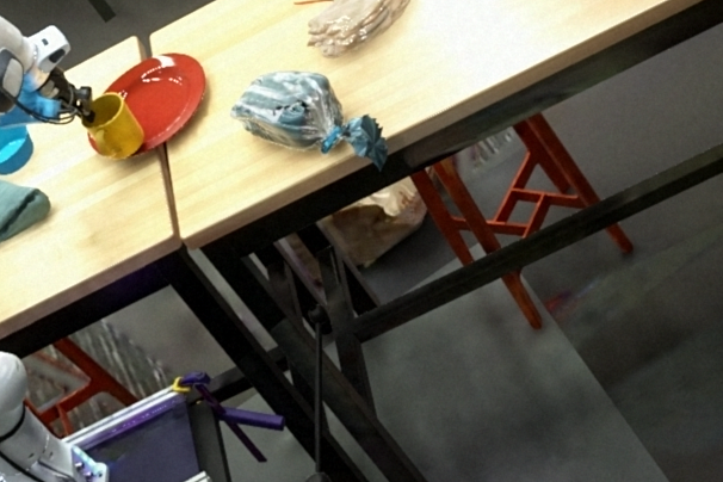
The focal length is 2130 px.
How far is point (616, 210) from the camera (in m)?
4.27
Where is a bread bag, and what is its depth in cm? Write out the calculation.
Position in the image: (294, 100)
Edge pixels: (304, 151), (322, 75)
Apparent size = √((322 - 304)² + (151 - 75)²) = 78 px
Actual size ≈ 14.1 cm
Depth = focal length × actual size / apparent size = 2130 × 14.1 / 78 = 385.0 cm
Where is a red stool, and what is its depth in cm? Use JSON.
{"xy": [555, 156], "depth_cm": 435.4}
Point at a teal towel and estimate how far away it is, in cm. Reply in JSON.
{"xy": [19, 204], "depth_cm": 399.2}
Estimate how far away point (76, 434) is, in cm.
382.4
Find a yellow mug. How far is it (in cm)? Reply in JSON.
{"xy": [112, 127], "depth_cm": 389.6}
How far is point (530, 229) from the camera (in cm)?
448.7
